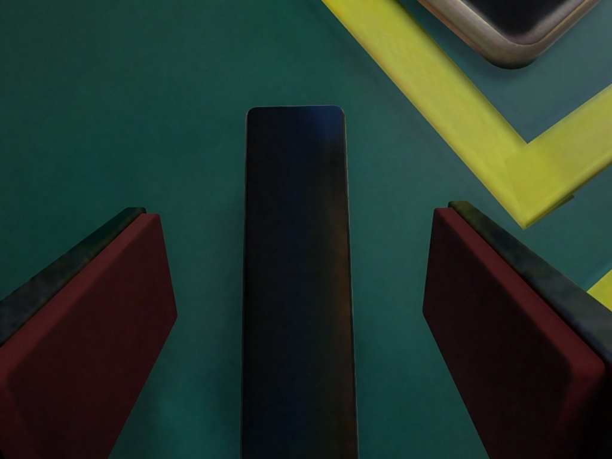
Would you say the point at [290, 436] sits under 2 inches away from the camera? no
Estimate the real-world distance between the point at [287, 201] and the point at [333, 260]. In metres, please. Approximately 0.017 metres.
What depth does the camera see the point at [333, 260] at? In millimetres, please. 85 millimetres, roughly.
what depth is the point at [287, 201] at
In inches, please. 3.4 inches, roughly.
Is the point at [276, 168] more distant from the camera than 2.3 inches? yes
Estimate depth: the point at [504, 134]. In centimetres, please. I'd say 13.6 centimetres.
